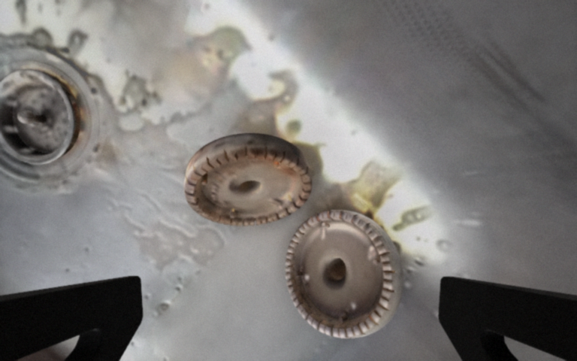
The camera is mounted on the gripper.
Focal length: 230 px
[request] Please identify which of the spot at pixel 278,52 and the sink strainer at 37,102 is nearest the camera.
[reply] The closer one is the spot at pixel 278,52.
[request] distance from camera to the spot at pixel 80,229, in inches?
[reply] 6.5 inches.
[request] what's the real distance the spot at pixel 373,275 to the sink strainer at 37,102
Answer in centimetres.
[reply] They're about 24.8 centimetres apart.
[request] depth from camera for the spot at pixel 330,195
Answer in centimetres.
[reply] I'd say 15.7 centimetres.
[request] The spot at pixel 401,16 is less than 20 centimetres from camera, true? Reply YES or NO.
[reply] YES
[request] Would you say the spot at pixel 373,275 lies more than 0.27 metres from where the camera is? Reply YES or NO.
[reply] NO
